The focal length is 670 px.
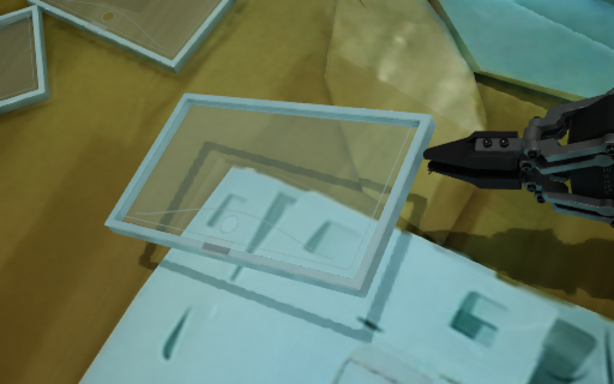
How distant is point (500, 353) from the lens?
20.00 inches

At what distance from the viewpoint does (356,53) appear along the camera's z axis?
68.1 centimetres

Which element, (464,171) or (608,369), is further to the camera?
(608,369)

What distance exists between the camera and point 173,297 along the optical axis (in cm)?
57.1

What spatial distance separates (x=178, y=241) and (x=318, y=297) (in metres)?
0.132

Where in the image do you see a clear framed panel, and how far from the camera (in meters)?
(331,183), 0.459 meters

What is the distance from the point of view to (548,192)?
1.336 feet

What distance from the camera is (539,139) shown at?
1.266ft

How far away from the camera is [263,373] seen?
52.9 cm

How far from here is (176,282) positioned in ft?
1.892

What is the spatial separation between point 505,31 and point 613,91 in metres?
0.281

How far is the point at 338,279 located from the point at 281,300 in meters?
0.152

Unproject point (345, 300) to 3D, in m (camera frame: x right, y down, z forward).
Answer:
(0.032, 0.089, 0.546)

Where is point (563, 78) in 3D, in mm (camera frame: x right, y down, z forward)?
(227, -100, 592)

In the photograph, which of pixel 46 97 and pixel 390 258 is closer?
pixel 390 258

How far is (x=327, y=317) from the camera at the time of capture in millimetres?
542

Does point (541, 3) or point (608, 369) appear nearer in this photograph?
point (608, 369)

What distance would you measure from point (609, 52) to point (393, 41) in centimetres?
20.5
